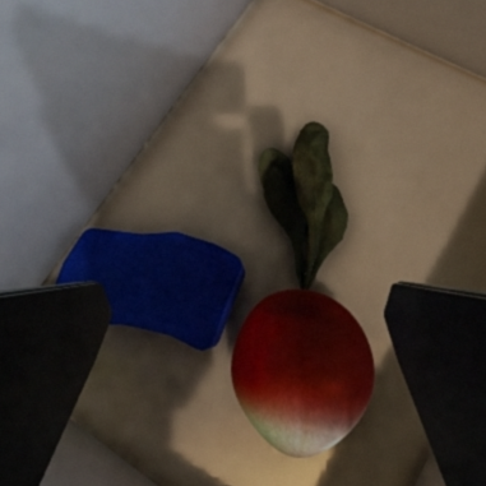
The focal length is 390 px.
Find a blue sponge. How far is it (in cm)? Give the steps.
Location: (184, 299)
Endpoints: (66, 257), (233, 303)
Size in pixels = sqrt((233 - 66)^2 + (303 - 257)^2) = 173 px
Actual size ≈ 11.0 cm
Depth = focal length * actual size / size in pixels = 390 * 11.0 / 173 = 24.8 cm
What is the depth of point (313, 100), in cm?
30.1
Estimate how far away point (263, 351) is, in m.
0.196
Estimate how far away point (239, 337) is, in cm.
21.5
